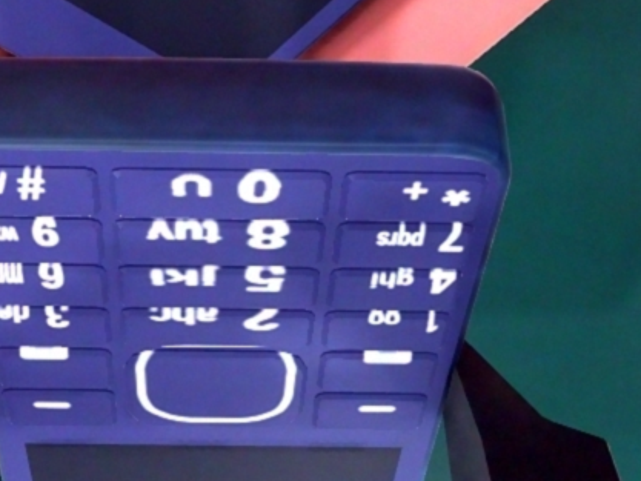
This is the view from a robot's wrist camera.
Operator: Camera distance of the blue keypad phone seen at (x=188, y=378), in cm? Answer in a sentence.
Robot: That's 17.3cm.
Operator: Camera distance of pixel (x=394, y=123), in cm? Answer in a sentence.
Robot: That's 14.1cm.
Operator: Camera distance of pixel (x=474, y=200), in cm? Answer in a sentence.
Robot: That's 14.6cm.
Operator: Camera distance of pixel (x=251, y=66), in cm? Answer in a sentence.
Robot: That's 14.4cm.
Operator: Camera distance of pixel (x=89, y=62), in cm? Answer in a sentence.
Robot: That's 14.3cm.
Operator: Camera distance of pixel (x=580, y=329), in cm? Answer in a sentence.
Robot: That's 32.9cm.
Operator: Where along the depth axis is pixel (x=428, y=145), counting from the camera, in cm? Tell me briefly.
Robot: Around 14.0cm.
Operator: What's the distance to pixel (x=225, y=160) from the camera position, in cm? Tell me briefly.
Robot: Around 14.0cm.
